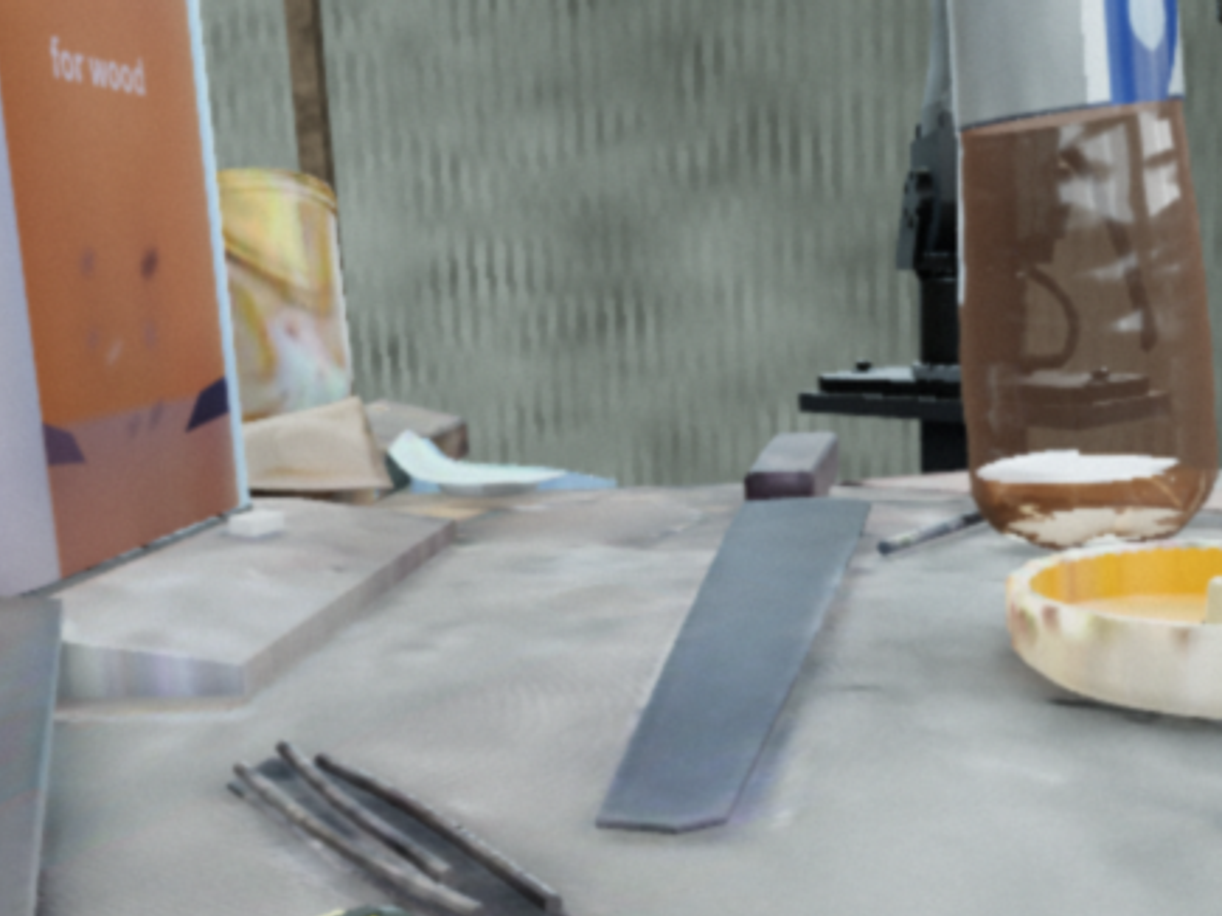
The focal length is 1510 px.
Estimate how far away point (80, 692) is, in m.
0.39
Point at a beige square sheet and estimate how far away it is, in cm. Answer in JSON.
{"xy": [273, 450], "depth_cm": 66.3}
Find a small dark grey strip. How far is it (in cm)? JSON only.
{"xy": [366, 838], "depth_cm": 28.0}
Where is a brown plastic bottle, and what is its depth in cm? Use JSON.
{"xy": [1080, 217], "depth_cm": 45.7}
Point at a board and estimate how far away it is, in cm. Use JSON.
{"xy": [217, 622], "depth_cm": 42.1}
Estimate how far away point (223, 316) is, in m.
0.55
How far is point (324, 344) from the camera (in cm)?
76.5
